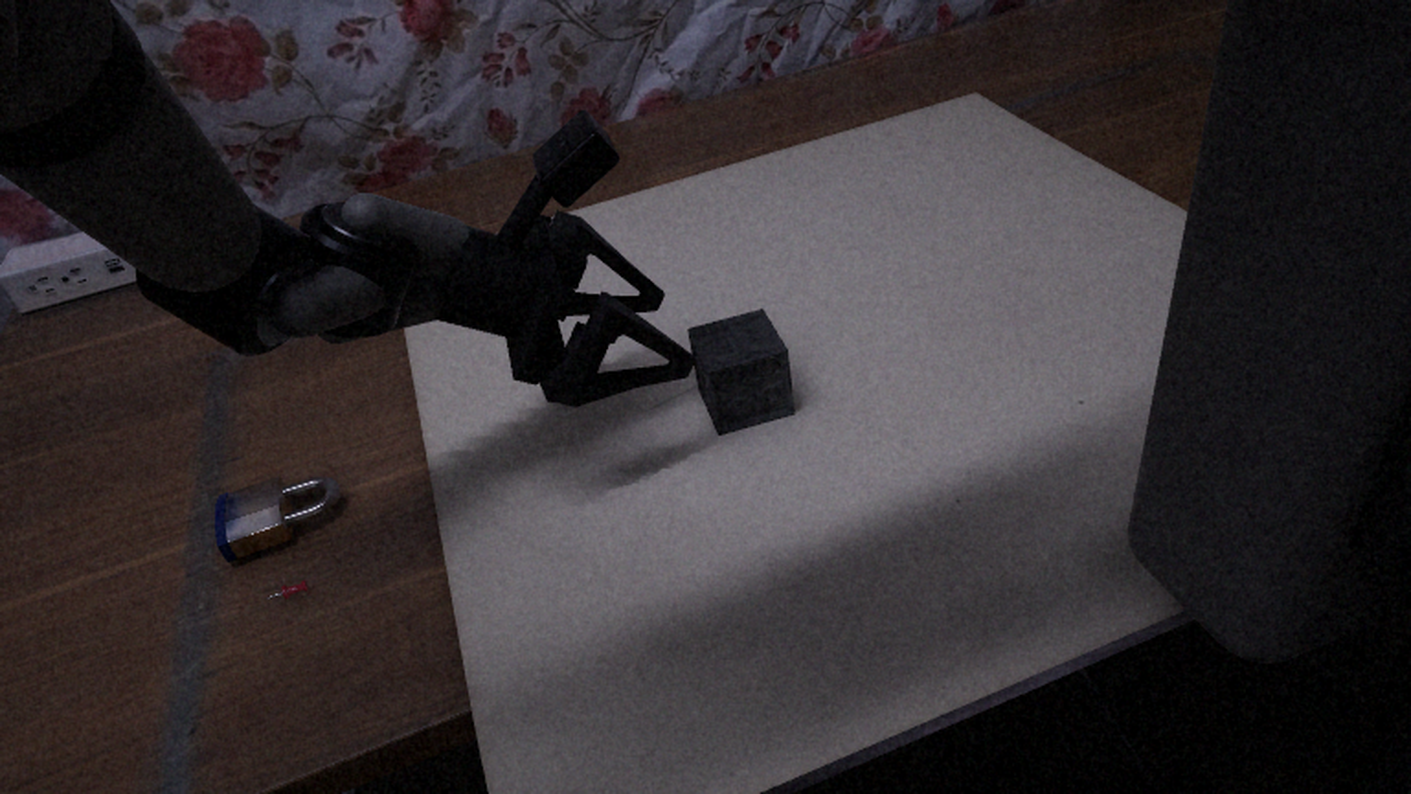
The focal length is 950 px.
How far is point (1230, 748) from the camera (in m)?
1.313
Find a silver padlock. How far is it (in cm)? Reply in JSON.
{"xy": [270, 524], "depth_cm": 60.6}
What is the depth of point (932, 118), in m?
0.964
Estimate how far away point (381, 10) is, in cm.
94.5
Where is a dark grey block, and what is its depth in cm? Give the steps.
Position in the image: (748, 397)
Endpoints: (729, 318), (757, 424)
Apparent span = √((757 − 729)² + (424 − 318)²) = 110 px
Real span ≈ 7.4 cm
Depth = focal length × real span / apparent span = 950 × 7.4 / 110 = 63.9 cm
